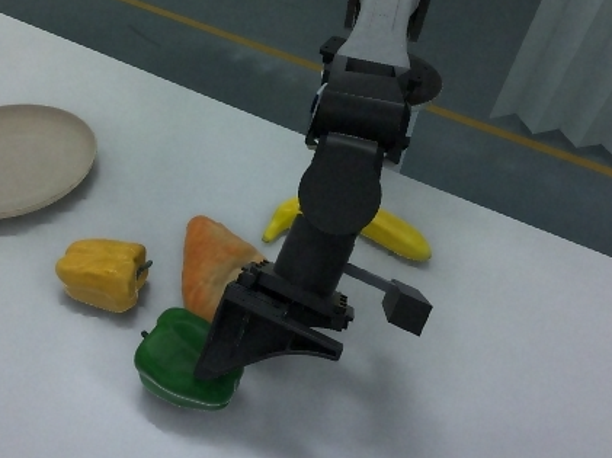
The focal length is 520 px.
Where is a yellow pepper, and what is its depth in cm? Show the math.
Location: (92, 269)
Endpoints: (64, 257), (143, 283)
Apparent span = √((143 - 64)² + (283 - 257)²) = 83 px
Actual span ≈ 8.5 cm
Distance from the camera = focal length × actual span / apparent span = 520 × 8.5 / 83 = 53.3 cm
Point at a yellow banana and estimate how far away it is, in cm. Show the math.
Location: (407, 242)
Endpoints: (392, 250), (407, 224)
Apparent span = √((407 - 392)² + (250 - 224)²) = 30 px
Actual span ≈ 3.5 cm
Distance from the camera = focal length × actual span / apparent span = 520 × 3.5 / 30 = 60.7 cm
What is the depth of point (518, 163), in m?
2.09
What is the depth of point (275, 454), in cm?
44.9
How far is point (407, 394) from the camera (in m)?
0.50
